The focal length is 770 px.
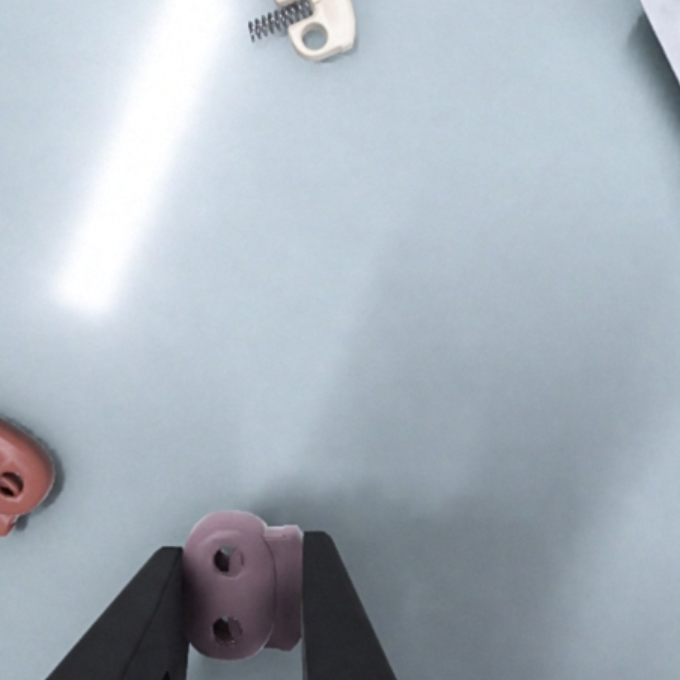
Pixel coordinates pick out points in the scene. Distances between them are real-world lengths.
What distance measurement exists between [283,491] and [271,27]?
71 mm

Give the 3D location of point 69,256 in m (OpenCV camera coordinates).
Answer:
(-0.042, -0.013, 0.120)

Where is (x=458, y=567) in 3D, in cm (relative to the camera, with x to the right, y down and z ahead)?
(1.9, 3.7, 12.6)

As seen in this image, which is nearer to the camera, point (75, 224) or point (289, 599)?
point (289, 599)

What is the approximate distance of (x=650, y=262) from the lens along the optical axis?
0.123m

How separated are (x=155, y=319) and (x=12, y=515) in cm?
3.7

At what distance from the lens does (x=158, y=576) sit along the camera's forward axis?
87 mm

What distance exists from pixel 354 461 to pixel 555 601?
0.134 ft

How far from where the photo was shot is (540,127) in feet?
0.397

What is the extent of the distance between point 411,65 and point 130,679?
0.306 ft

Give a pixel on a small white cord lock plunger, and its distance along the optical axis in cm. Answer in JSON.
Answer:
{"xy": [324, 2], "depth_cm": 11.5}

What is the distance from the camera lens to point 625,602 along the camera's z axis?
12.8cm

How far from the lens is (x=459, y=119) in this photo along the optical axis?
120 millimetres

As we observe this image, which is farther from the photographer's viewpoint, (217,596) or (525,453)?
(525,453)

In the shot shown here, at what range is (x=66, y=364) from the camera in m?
0.121

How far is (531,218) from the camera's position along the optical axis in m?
0.122

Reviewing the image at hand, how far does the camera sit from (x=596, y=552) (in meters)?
0.127
